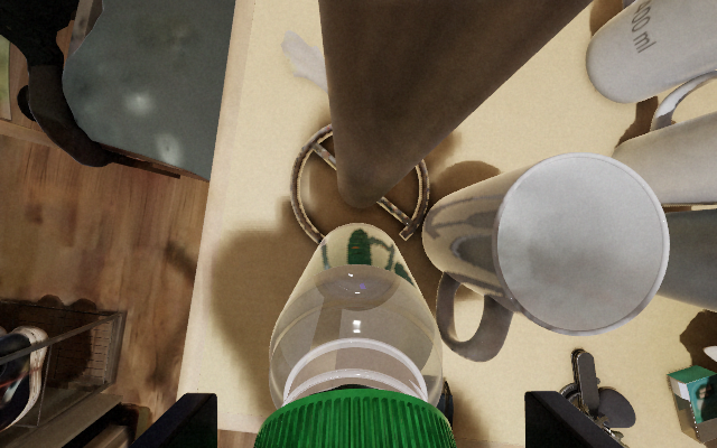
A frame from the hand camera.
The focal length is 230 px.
1. Give the depth of the white mug at (580,220) relative to the camera. Answer in millimetres. Use a full sentence.
The distance from the camera to the white mug at (580,220) is 149 mm.
2. Which is nearer to the camera, would you say: point (73,5) or point (404,239)? Use a full sentence.
Of point (73,5) and point (404,239), the camera is closer to point (404,239).
3. How much distance separates the camera from the round metal holder at (326,155)? Answer in millimetres. Use a full sentence.
Along the camera's viewing axis, the round metal holder at (326,155) is 216 mm out.
4. From the camera's point of view, is point (489,235) or point (157,89) farther away? Use a full sentence.
Comparing point (489,235) and point (157,89), the more distant object is point (157,89).
5. Estimate depth: point (319,215). Answer in millimetres. Tell me briefly.
The distance from the camera to point (319,215) is 227 mm.
6. Along the viewing direction, how far away is point (257,46)? Answer in millimetres. Use a full sentence.
Seen from the camera, point (257,46) lies at a depth of 226 mm.
7. If I'm looking through this camera, how far away is point (141,239)? Answer in millimetres. Tell me briefly.
The camera sees point (141,239) at a depth of 966 mm.
8. How distant is the white mug at (580,220) from the round metal holder at (326,155)? Answer in millimetres. Use a full sentence.
Taking depth into account, the round metal holder at (326,155) and the white mug at (580,220) are 196 mm apart.
